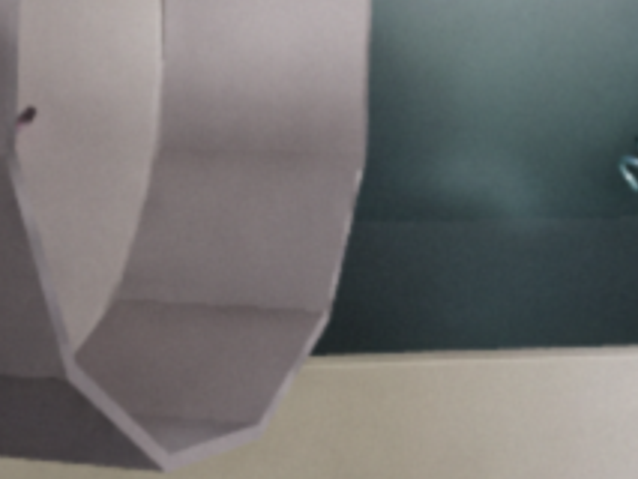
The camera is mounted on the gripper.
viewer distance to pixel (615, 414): 10 inches
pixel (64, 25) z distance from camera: 8 inches
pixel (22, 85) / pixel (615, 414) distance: 4 inches
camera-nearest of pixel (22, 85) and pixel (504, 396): pixel (22, 85)
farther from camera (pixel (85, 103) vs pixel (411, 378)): pixel (411, 378)
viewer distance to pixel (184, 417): 7 inches
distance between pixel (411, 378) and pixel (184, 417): 3 inches
